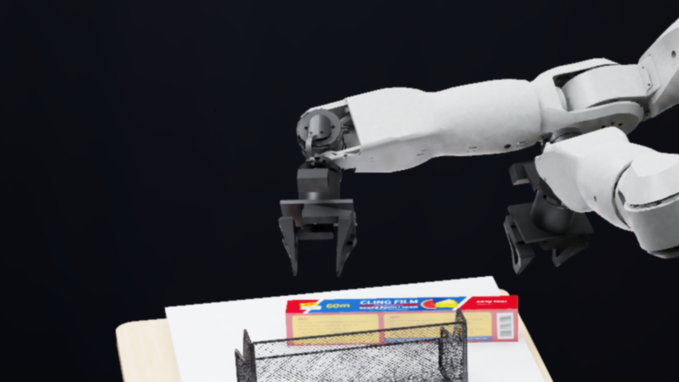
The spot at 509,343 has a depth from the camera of 448 cm.
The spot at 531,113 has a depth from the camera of 442 cm.
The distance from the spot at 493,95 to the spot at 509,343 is 37 cm.
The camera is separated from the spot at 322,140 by 434 cm.
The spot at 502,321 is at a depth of 448 cm.
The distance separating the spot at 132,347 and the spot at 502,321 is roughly 56 cm.
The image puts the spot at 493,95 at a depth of 441 cm.
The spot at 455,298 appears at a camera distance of 451 cm.
